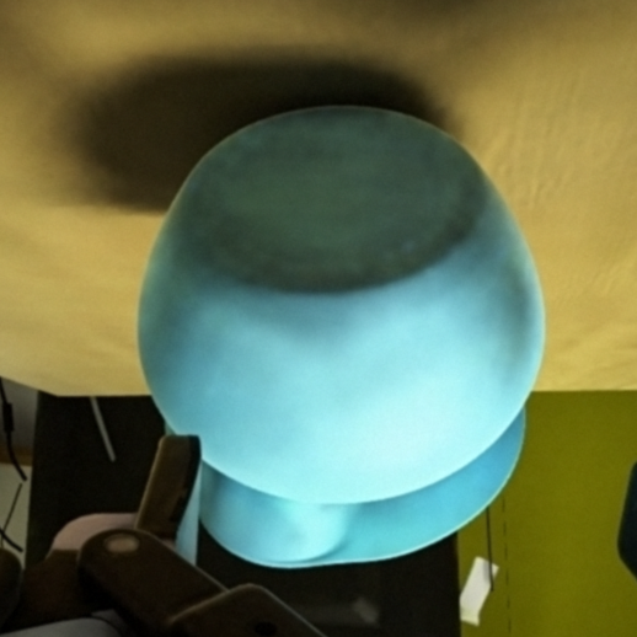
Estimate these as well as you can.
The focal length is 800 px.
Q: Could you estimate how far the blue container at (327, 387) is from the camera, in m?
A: 0.157m
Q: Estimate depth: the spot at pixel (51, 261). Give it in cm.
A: 31.8cm
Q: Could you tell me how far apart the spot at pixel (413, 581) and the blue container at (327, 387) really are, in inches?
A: 28.7in
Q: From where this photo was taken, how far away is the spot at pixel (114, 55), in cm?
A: 17.6cm
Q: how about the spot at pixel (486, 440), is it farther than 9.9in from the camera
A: No
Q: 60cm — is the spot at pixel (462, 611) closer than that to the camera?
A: No
